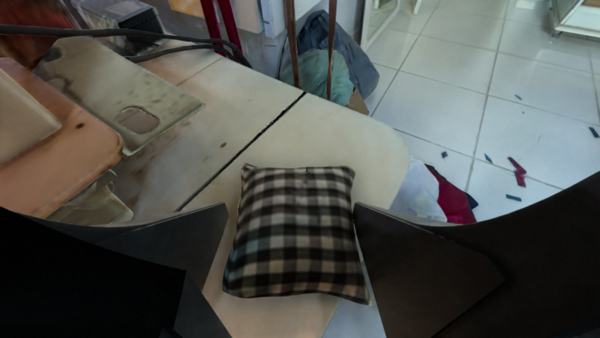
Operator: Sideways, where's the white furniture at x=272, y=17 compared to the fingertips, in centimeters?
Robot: Probably 3.2 cm left.
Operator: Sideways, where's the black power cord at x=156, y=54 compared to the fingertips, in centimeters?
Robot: Probably 16.4 cm left.
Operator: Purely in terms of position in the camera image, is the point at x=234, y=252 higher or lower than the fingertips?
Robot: The point at x=234, y=252 is lower in the camera image.
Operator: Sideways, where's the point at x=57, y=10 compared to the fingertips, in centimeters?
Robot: Probably 23.3 cm left.
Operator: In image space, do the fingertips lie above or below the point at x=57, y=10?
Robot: The fingertips appear below the point at x=57, y=10 in the photo.
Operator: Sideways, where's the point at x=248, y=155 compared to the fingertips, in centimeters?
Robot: Probably 3.9 cm left.
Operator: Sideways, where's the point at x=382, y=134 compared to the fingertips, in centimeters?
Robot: Probably 8.0 cm right.
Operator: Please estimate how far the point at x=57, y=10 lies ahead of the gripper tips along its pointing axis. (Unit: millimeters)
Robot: That'd be 183 mm.
